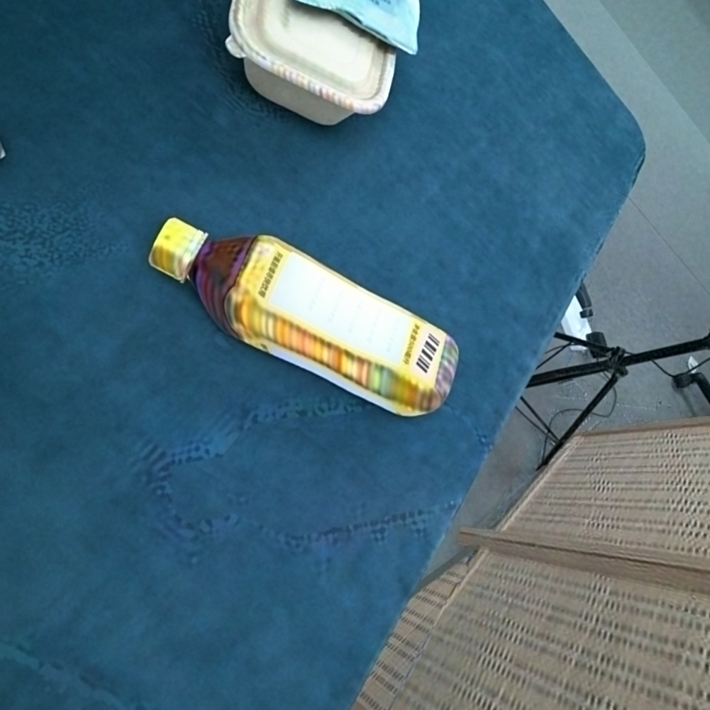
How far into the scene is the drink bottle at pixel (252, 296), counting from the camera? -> Approximately 27.9 centimeters.
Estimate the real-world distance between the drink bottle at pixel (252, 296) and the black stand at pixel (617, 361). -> Approximately 96.2 centimeters.
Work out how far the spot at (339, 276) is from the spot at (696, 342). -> Approximately 85.9 centimeters.
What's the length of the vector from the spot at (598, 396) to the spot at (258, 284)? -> Approximately 104.7 centimeters.
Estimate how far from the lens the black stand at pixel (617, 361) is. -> Approximately 101.4 centimeters.
